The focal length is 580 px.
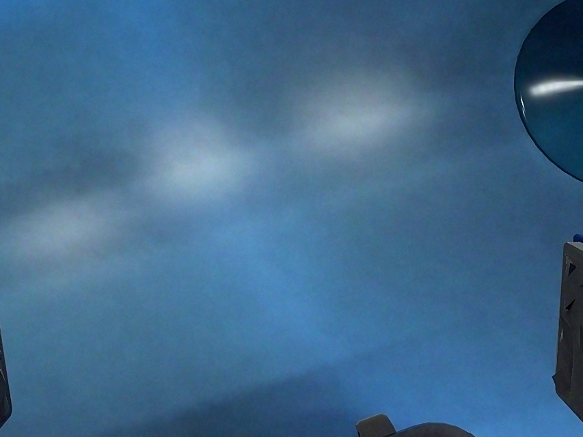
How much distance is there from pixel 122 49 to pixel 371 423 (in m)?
0.742

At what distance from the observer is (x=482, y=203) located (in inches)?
38.30

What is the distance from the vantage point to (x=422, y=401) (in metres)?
0.921

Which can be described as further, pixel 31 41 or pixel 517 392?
pixel 31 41

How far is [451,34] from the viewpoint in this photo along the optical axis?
1020mm

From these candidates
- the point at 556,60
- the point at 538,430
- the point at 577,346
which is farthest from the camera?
the point at 556,60

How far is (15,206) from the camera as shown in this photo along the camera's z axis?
3.148 feet

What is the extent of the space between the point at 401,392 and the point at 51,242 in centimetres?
62.4

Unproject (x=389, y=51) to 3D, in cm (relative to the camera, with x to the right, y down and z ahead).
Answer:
(17.2, -29.3, 101.3)

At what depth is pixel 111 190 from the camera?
3.170 ft

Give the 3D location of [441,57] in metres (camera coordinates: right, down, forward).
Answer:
(0.261, -0.281, 1.012)

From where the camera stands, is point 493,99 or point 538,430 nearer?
point 538,430

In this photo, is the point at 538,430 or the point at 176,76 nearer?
the point at 538,430

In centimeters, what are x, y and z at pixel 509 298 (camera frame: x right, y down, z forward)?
(35.4, 13.0, 94.9)

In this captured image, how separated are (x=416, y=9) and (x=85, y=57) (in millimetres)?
594

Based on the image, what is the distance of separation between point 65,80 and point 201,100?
245 mm

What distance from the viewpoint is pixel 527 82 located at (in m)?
0.990

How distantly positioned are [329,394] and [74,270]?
46.3 cm

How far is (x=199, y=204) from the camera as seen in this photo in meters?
0.965

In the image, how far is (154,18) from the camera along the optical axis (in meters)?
1.017

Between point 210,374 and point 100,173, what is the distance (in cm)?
38.6

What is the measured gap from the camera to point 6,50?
39.49 inches

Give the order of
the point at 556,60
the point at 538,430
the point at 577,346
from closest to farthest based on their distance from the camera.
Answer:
the point at 577,346, the point at 538,430, the point at 556,60
